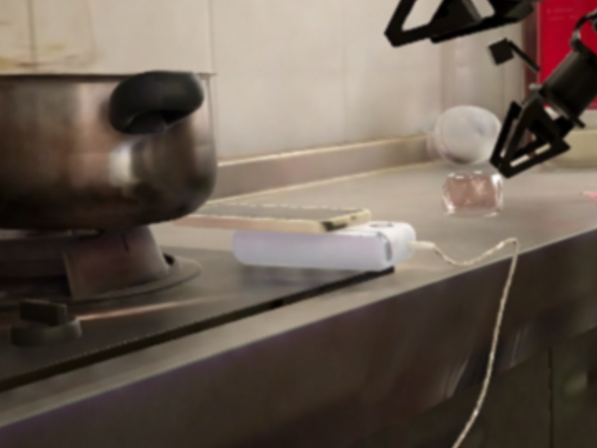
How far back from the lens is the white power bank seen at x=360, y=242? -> 0.983m
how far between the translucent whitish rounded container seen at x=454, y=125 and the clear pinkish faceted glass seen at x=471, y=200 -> 0.637m
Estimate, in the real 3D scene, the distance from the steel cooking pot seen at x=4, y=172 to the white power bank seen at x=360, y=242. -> 0.286m
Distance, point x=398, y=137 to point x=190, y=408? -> 1.287m
